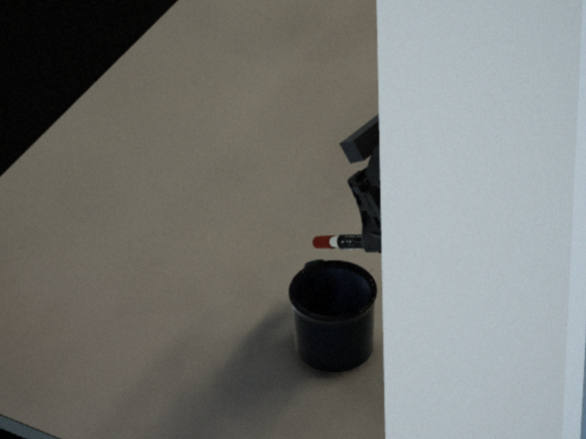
- If I drew a straight line from the dark blue mug seen at [334, 308] to the marker seen at [339, 242], how long would it be, in m? Tell me briefly.
- About 0.17 m apart.
- Range to the marker seen at [339, 242], in m? Tell me briefly.
- Roughly 2.88 m from the viewpoint.
- Find the distance between the dark blue mug seen at [334, 308] and the camera. Answer in m. Tell me briefly.
- Roughly 3.02 m from the viewpoint.
- How far off is point [281, 204] from whoever took this picture, in m? Tell me briefly.
- Roughly 3.21 m.
- Distance of point [87, 255] from the lens, in m? Tell me briefly.
- About 3.15 m.
